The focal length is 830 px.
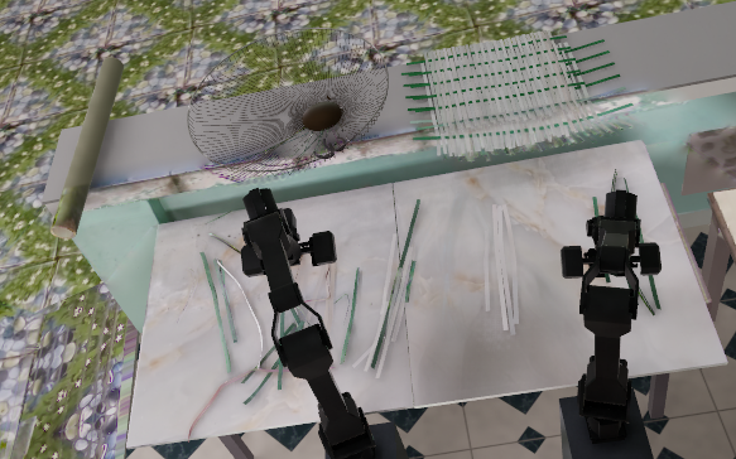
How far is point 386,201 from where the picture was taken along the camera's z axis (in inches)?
78.25

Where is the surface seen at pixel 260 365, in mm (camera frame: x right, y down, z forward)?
(-228, 288, 1767)

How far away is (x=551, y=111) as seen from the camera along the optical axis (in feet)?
6.273

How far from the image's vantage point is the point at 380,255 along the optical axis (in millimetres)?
1889

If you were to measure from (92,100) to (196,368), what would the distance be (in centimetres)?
80.7

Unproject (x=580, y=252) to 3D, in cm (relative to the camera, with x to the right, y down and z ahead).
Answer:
(41.5, 4.6, 162.2)

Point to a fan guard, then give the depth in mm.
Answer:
[321,122], 2011 mm

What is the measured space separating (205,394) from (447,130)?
802 millimetres

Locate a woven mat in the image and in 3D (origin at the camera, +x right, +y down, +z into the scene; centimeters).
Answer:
(501, 91), at (32.1, -33.2, 198.0)

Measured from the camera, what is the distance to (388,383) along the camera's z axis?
1.680 meters

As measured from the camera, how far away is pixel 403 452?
66.46 inches

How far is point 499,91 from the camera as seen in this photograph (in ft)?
6.501

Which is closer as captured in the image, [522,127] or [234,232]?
[522,127]

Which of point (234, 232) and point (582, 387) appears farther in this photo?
point (234, 232)

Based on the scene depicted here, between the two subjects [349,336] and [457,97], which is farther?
[457,97]

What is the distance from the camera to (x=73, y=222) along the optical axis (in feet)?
6.218

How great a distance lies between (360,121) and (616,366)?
0.882 metres

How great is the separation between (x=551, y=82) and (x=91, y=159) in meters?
1.130

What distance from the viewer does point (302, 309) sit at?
1839mm
